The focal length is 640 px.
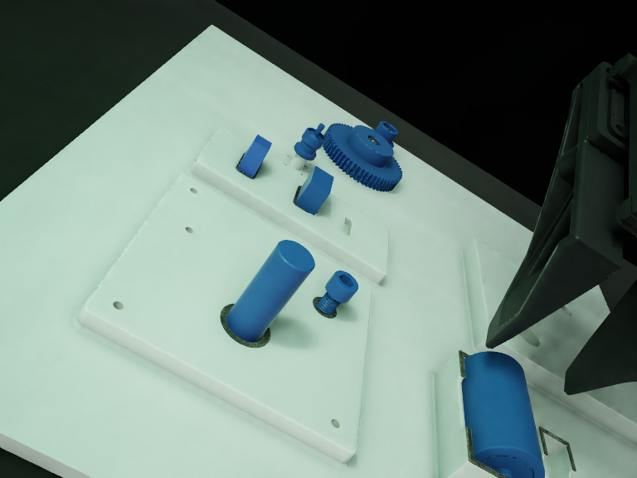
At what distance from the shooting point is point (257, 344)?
249 mm

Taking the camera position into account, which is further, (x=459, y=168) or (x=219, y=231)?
(x=459, y=168)

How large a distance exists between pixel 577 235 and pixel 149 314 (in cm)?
15.1

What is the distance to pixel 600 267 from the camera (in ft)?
0.734

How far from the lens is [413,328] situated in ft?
1.103

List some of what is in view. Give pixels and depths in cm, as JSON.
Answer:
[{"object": "blue angular block", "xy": [315, 194], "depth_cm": 34.1}, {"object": "small blue block", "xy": [260, 145], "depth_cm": 33.7}, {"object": "small blue cylinder", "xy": [264, 309], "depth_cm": 23.8}]

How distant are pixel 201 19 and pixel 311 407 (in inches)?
14.64

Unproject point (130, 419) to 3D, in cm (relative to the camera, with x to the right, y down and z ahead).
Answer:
(-6.0, 5.8, 20.5)

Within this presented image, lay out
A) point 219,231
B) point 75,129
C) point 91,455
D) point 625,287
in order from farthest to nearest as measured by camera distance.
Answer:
point 625,287 > point 75,129 > point 219,231 > point 91,455

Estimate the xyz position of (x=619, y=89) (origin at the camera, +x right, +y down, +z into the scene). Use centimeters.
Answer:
(12.5, -6.2, 26.8)

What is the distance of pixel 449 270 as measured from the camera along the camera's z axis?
41.0 centimetres

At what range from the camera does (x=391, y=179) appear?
1.441 ft

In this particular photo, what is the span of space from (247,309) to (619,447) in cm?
24.8

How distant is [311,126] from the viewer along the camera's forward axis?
45.7 centimetres

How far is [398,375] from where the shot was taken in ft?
0.982

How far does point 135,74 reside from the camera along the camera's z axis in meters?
0.387

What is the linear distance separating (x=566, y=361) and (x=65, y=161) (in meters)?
0.292

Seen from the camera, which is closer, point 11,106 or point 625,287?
point 11,106
